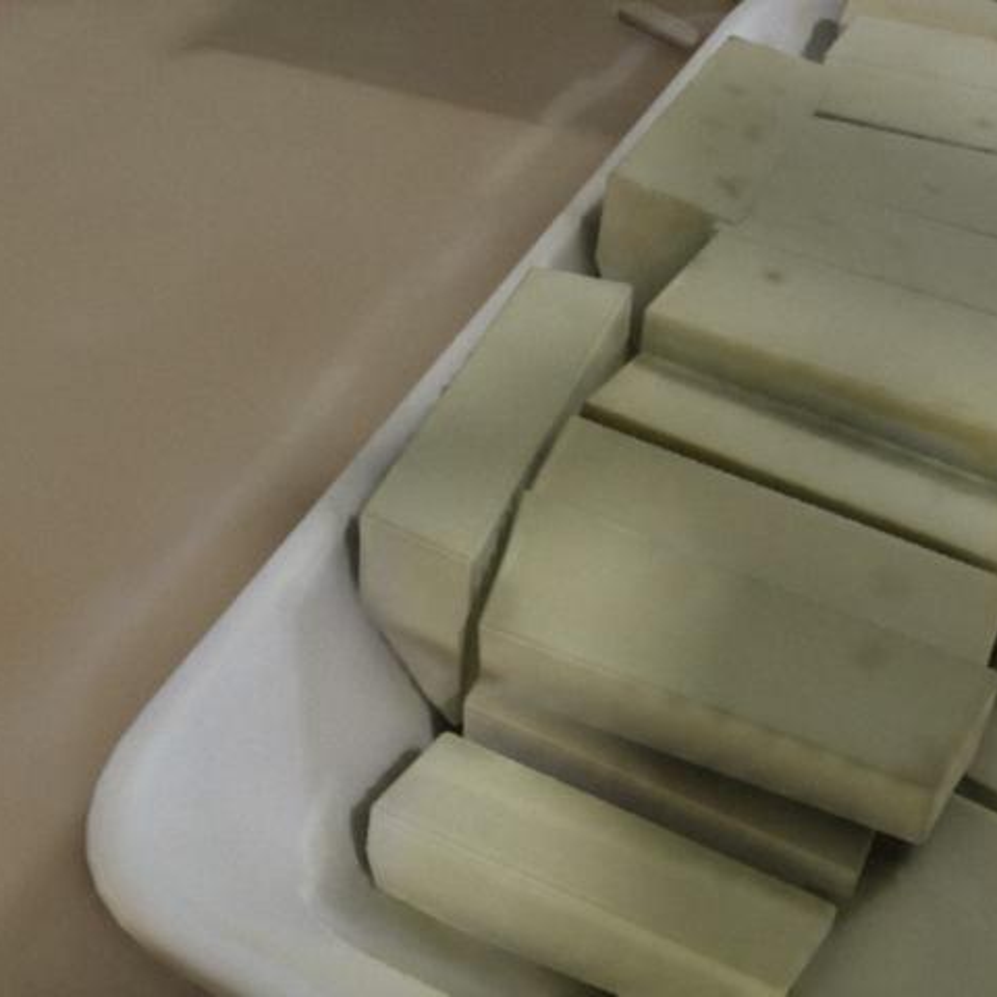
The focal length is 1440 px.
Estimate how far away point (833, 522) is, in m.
0.168
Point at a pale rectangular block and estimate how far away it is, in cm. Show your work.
Pixel: (873, 701)
Edge pixels: (492, 583), (971, 760)
Size in the image = √((971 - 492)² + (760 - 583)²) = 511 px
Physical size ≈ 5.3 cm
Depth = focal length · physical size / size in the image = 1440 · 5.3 / 511 = 14.9 cm
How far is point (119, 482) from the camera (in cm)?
23.5
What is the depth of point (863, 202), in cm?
21.4
